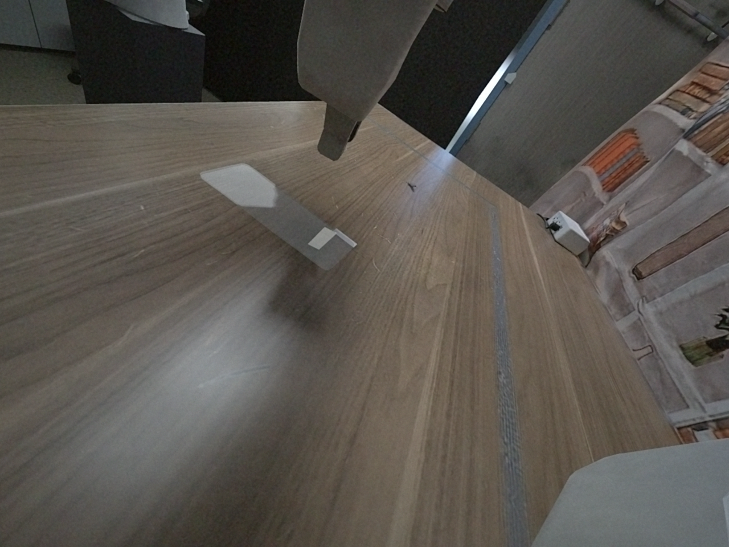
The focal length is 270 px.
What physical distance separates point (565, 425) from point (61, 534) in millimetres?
343

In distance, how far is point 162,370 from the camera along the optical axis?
0.462 feet

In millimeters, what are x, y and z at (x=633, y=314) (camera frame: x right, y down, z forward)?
(493, 75, 491)

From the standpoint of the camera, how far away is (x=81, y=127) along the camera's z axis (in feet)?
0.738

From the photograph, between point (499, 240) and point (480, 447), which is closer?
point (480, 447)

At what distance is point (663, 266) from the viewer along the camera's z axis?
1.603 ft

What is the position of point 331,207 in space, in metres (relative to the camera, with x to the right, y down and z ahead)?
(-0.039, -0.079, 0.321)

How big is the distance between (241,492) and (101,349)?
0.324 feet

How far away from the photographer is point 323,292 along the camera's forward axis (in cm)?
22.8

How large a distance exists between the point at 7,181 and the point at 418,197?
1.474 ft

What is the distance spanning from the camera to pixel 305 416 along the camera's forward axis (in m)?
0.157

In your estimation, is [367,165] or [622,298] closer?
[367,165]

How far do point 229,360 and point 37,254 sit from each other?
0.120 metres

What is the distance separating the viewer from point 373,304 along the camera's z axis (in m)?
0.245

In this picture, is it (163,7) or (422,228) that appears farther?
(163,7)

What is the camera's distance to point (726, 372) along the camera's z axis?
0.340 m

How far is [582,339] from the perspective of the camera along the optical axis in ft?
1.302

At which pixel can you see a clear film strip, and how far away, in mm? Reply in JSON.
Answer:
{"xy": [253, 198], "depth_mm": 260}
